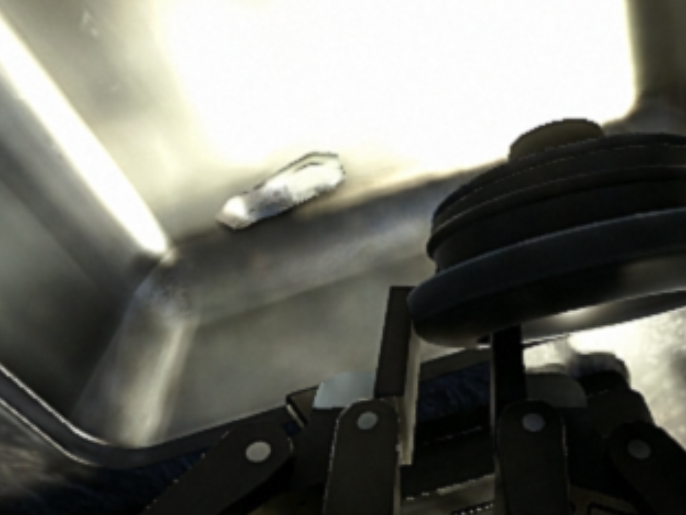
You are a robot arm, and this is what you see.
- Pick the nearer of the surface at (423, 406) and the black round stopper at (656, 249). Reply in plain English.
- the black round stopper at (656, 249)
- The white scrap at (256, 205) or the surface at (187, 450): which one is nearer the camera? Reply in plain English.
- The closer one is the surface at (187, 450).
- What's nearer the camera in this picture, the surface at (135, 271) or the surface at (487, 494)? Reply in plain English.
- Should be the surface at (487, 494).
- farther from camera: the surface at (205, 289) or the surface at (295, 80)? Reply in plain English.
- It's the surface at (205, 289).
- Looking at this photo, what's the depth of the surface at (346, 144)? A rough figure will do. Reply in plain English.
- Roughly 39 cm.
